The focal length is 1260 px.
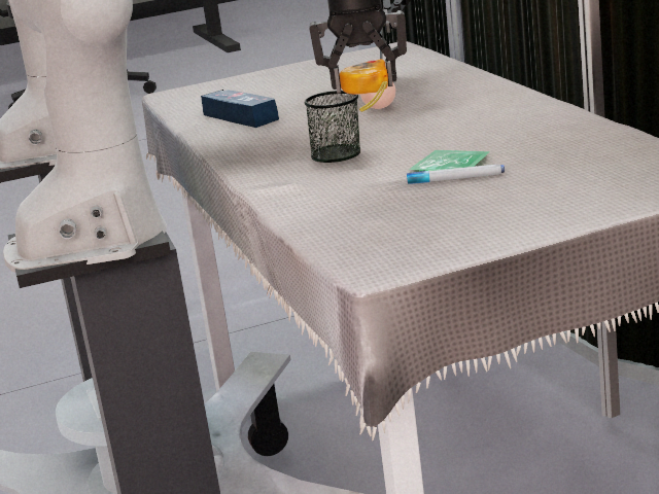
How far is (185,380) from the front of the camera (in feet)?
5.834

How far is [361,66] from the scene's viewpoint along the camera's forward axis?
182.5cm

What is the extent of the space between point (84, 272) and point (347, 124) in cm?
50.6

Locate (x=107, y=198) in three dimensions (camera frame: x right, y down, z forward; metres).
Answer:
(-0.292, -0.064, 1.661)

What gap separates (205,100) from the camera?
230.8 cm

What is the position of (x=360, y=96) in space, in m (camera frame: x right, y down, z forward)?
(0.055, -0.265, 2.216)

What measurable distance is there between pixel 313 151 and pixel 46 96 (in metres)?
0.485

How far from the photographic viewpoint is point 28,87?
2136 mm

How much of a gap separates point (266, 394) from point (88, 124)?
1.006m

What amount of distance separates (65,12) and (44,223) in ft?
0.966

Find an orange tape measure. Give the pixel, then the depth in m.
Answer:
[361, 73], 1.800 m

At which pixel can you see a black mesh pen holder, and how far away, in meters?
[330, 150], 1.965 meters

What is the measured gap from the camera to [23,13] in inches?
64.40

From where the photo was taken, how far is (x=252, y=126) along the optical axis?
87.13 inches

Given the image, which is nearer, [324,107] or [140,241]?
[140,241]

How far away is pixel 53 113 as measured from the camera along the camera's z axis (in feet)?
5.412

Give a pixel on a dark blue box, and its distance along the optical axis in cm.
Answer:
[259,106], 220.5 cm

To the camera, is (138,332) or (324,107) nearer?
(138,332)

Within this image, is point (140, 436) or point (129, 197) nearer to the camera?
point (129, 197)

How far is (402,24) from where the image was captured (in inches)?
70.54
